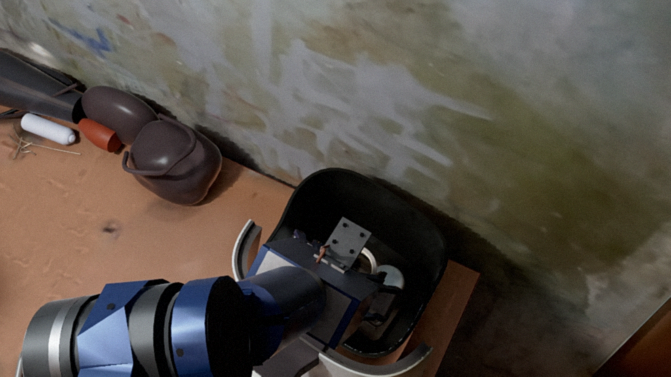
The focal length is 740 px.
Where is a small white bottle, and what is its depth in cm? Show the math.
Location: (51, 127)
Endpoints: (21, 119), (75, 139)
Apparent span = √((75 - 21)² + (139 - 119)²) = 58 px
Real span ≈ 6.9 cm
Distance = focal length · real span / apparent span = 740 · 6.9 / 58 = 88.0 cm
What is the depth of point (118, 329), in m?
0.358
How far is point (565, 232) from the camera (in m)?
0.698
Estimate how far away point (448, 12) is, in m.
0.537
